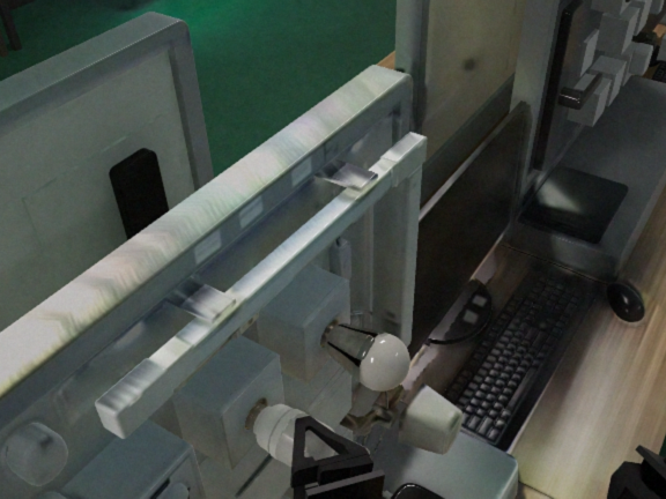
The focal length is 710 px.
How far back from the lens is the mouse at (619, 298) (metres)? Just the number. Answer: 1.41
What depth does the camera see the black monitor at (480, 188) at (metres)? Just the number. Answer: 1.27
What's the z-distance of the white light bulb at (278, 431) from the camera (metres)? Just the number. Answer: 0.64
What's the distance to the black keyboard at (495, 418) from the camera position (metres)? Just the number. Answer: 1.22
If I'm looking through this camera, how far away is the spot at pixel (508, 358) (metres)? Just the number. Answer: 1.32
